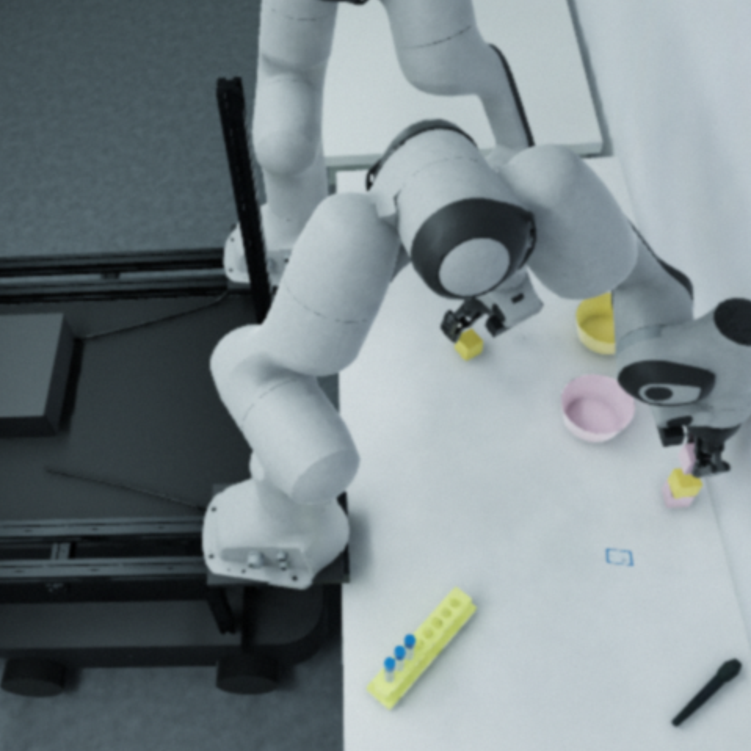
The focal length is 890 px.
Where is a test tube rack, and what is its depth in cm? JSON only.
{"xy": [439, 623], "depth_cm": 131.7}
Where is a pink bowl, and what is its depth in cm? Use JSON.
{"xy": [594, 417], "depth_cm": 150.2}
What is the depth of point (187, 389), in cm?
162.3
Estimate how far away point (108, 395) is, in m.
1.628
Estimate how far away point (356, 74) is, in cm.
203.4
